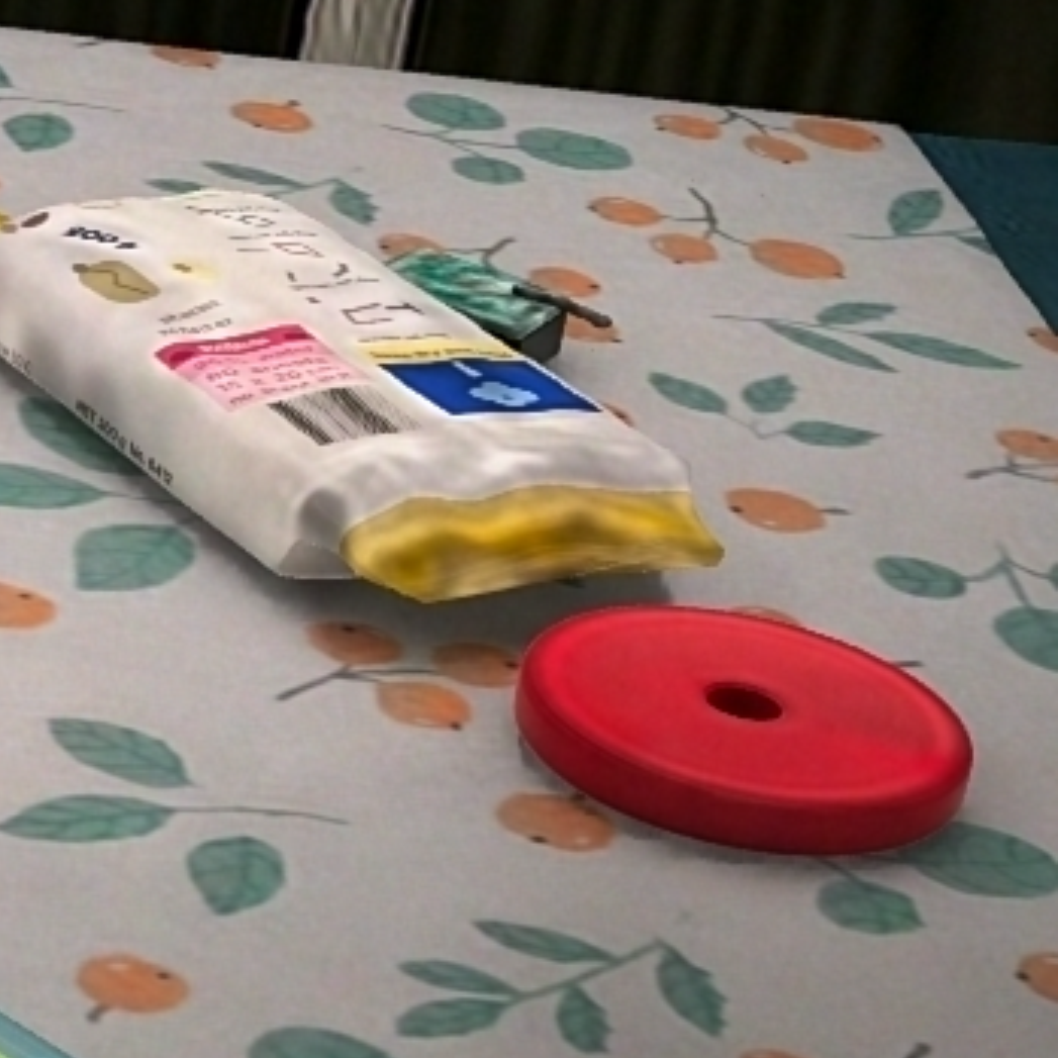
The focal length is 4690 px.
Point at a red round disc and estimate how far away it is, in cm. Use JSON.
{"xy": [826, 774], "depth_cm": 97.4}
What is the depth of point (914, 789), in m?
0.973
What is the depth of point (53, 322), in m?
1.129
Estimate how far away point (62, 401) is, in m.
1.126
